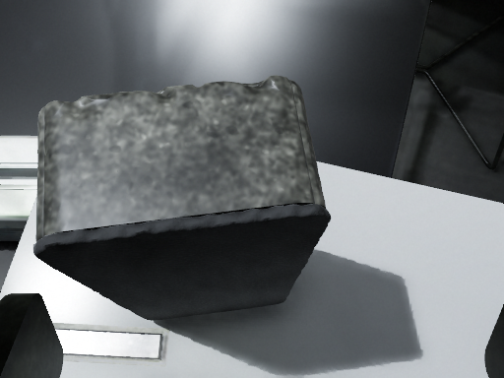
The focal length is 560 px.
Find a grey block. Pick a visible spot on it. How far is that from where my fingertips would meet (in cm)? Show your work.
Where the fingertips would meet: pixel (272, 272), depth: about 11.9 cm
Grey block: pixel (105, 221), depth: about 9.1 cm
Forward = object depth - fingertip depth = 9.1 - 11.9 = -2.8 cm
Right of the fingertips: about -2.8 cm
Down from the fingertips: about -1.2 cm
Distance = sqrt(forward^2 + right^2 + down^2) = sqrt((-2.8)^2 + (-2.8)^2 + (-1.2)^2) = 4.1 cm
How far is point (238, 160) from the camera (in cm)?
9.5
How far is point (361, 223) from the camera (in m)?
0.224
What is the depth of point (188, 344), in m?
0.208
